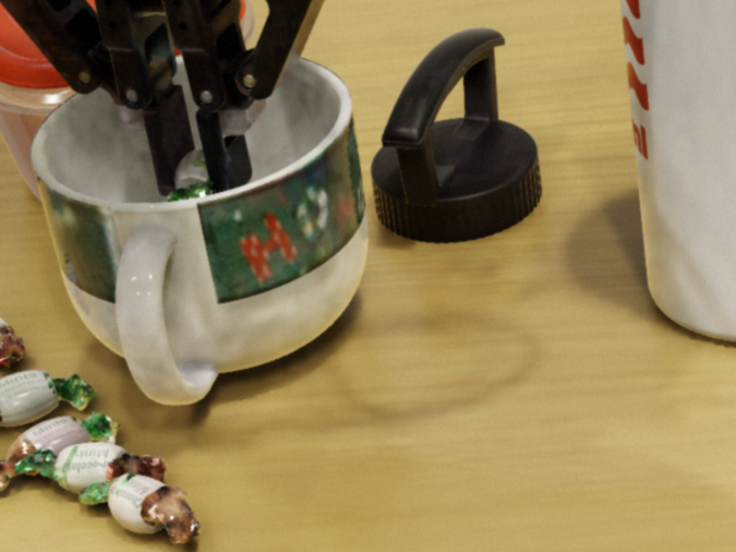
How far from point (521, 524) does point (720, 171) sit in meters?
0.145

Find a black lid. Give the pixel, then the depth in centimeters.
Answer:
[444,166], 111.1 centimeters

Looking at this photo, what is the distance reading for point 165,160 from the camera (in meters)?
1.011

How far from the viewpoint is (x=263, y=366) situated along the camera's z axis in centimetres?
104.3

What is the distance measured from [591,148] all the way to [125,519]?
300 mm

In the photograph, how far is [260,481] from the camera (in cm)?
97.8

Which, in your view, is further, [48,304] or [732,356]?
[48,304]

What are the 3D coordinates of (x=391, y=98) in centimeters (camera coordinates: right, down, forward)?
(1.1, -7.8, 121.8)

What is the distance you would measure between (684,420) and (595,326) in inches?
2.90

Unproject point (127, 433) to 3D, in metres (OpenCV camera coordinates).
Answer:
(-0.088, 0.058, 1.016)

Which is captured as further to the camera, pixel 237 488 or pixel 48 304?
pixel 48 304

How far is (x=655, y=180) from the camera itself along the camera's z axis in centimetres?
99.6

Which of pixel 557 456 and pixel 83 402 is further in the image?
pixel 83 402

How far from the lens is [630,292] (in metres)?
1.052

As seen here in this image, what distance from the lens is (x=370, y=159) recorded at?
3.846 feet

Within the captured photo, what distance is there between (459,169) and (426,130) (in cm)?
4.1

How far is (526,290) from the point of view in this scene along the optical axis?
106.4 cm

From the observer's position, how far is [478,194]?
1.092m
